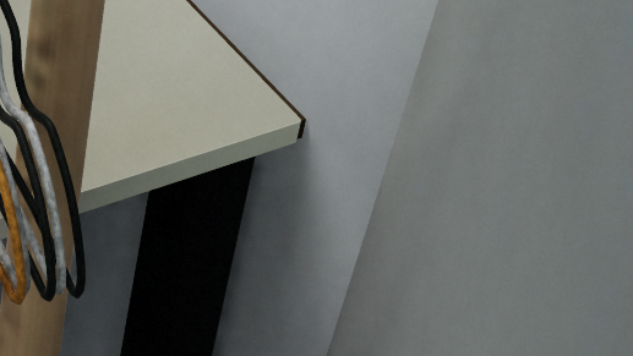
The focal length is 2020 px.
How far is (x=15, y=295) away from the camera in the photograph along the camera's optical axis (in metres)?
0.812

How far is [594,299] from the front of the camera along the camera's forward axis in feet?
1.770

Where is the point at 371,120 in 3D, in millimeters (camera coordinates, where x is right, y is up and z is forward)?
(30, 31, 1107)

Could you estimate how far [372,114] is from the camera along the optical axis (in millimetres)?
1104

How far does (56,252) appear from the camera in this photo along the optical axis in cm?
81.4

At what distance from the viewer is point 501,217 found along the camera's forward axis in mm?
702

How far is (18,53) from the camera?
835 millimetres

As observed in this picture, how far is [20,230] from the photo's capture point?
31.52 inches

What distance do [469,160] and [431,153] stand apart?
0.111 metres

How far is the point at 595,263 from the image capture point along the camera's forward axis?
0.547 metres

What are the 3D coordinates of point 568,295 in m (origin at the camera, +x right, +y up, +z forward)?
(0.072, -0.033, 0.571)

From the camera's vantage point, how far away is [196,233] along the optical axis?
1.203 m

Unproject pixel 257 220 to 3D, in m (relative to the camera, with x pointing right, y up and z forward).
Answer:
(-0.036, -0.026, 1.231)

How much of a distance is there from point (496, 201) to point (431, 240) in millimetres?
137
